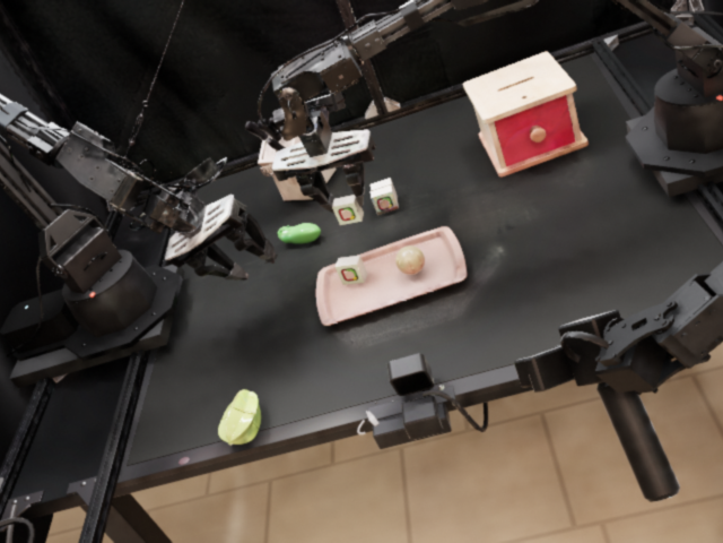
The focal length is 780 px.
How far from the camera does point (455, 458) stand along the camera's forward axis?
1.82 meters

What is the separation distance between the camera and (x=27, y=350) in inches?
49.60

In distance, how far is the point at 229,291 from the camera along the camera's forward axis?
4.172 feet

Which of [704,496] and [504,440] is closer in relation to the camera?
[704,496]

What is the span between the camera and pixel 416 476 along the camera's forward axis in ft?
5.95

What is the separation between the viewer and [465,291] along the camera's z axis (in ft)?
3.52

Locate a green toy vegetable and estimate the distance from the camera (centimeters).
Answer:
[296,231], 128.7 centimeters

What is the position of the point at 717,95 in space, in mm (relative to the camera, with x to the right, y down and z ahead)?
(464, -229, 1020)

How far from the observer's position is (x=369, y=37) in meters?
0.97

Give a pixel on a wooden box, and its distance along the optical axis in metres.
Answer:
[523,127], 1.215 metres

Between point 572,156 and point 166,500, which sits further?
point 166,500

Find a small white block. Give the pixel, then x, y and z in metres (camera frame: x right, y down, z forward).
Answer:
(346, 214), at (-0.023, -0.086, 1.167)

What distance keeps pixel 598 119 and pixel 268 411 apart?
0.72 metres

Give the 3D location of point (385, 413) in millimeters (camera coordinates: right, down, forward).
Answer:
(30, 173, 951)

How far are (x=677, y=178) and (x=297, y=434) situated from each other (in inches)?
23.86

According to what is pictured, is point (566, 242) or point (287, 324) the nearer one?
point (566, 242)

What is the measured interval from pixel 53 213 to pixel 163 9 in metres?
0.47

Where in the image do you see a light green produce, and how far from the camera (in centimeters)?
(245, 405), 99.5 centimeters

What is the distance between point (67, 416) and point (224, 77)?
2.304ft

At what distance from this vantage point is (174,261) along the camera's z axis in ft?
3.65

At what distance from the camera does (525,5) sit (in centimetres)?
98.7
